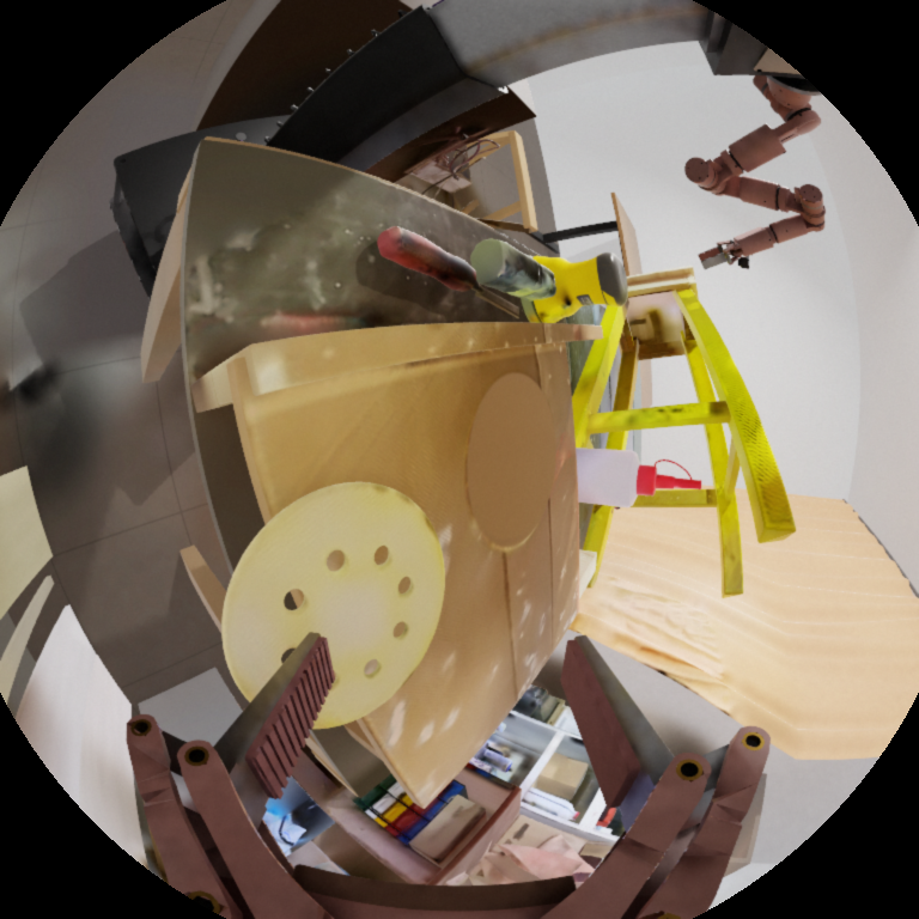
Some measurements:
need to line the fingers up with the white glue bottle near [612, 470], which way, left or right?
Right.
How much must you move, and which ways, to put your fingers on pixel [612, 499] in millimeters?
That's 160 millimetres to the right, 4 millimetres up and 220 millimetres forward.
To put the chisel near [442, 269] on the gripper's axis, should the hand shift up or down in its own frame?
To aim directly at the chisel near [442, 269], the end effector must shift, in its own frame, up.
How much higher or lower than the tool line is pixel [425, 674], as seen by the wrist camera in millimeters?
63 millimetres down relative to the gripper axis.
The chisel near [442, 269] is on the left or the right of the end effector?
Easy: left.
